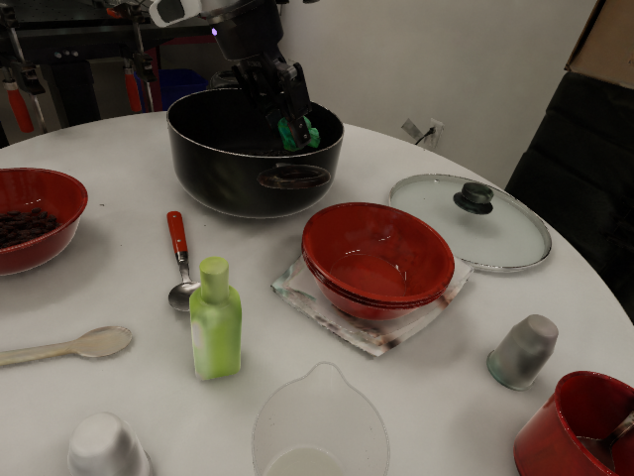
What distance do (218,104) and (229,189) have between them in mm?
219

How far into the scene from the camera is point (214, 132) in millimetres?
652

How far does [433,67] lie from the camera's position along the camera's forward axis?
5.099ft

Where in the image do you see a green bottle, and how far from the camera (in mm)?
[219, 340], 313 mm

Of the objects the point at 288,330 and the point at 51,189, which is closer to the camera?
the point at 288,330

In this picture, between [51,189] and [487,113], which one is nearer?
[51,189]

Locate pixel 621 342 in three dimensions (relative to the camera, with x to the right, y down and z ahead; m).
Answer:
(0.348, 0.119, 0.445)

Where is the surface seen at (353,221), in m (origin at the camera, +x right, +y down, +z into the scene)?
(0.044, -0.020, 0.479)

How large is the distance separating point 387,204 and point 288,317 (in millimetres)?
284

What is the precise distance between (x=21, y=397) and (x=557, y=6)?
1.563 m

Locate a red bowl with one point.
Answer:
[395, 260]

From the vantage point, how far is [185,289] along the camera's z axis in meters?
0.420

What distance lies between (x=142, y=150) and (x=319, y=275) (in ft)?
1.445

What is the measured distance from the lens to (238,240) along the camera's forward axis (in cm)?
49.8

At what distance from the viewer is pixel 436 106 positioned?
1.601m

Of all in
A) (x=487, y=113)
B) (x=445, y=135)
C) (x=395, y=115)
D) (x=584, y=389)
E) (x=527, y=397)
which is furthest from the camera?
(x=395, y=115)

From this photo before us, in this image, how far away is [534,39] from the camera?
4.173 feet

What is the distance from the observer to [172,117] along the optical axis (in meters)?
0.547

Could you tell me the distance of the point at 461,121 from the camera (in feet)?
5.073
